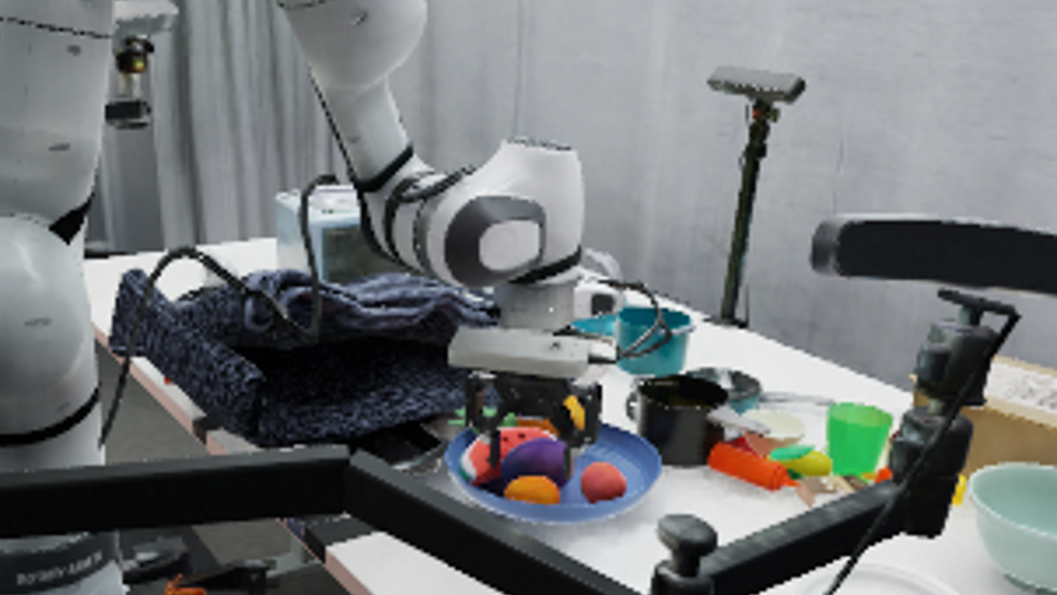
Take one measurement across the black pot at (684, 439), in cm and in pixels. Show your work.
Physical size ≈ 14.3 cm
Edge pixels: (637, 421), (758, 421)
Apparent size = 758 − 637 = 121 px
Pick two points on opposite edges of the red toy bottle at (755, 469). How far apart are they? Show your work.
Physical size ≈ 10.7 cm
Edge pixels: (711, 453), (797, 486)
Apparent size = √((797 − 711)² + (486 − 453)²) = 92 px
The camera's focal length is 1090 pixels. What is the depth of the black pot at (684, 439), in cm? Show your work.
Depth = focal length × physical size ÷ apparent size = 1090 × 14.3 ÷ 121 = 128.8 cm
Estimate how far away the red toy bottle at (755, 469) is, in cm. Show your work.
Depth = focal length × physical size ÷ apparent size = 1090 × 10.7 ÷ 92 = 126.8 cm
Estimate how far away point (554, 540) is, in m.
1.155
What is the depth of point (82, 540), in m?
0.851
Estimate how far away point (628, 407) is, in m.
1.467
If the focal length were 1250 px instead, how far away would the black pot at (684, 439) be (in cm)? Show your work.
Depth = focal length × physical size ÷ apparent size = 1250 × 14.3 ÷ 121 = 147.7 cm
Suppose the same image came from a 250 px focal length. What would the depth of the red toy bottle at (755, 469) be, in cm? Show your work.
Depth = focal length × physical size ÷ apparent size = 250 × 10.7 ÷ 92 = 29.1 cm
